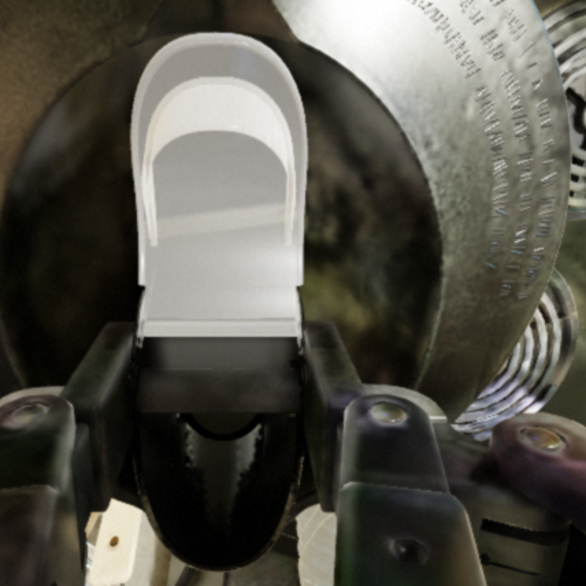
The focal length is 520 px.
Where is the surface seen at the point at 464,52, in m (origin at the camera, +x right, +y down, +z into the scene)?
(0.032, -0.045, 0.100)

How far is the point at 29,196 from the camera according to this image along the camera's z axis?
0.339ft

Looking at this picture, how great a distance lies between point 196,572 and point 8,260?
0.405 meters

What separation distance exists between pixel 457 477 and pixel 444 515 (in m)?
0.024

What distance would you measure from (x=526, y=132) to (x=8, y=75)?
10.2cm

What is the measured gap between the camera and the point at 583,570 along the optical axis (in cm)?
7.7

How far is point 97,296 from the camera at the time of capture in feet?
0.429

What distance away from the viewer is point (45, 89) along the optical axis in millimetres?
92

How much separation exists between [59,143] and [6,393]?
0.062 meters

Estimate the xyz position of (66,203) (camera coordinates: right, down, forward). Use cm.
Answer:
(-5.2, -2.0, 11.3)

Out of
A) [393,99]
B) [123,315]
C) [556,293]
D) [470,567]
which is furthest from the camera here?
[556,293]

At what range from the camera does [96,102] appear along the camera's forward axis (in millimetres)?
98

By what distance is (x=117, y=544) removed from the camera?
0.298 m

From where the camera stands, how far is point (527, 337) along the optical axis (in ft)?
1.713

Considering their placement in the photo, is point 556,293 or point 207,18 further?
point 556,293

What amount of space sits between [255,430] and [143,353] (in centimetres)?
4.5

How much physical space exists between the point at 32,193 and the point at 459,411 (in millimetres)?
112

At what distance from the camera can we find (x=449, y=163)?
0.351ft

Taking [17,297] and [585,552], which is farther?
[17,297]

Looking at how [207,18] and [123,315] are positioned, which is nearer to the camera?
[207,18]

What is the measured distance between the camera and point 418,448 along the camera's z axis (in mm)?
68

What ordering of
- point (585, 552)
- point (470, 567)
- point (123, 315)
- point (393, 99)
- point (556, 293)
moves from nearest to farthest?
point (470, 567), point (585, 552), point (393, 99), point (123, 315), point (556, 293)

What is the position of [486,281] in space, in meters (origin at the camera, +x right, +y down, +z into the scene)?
(0.042, -0.003, 0.120)
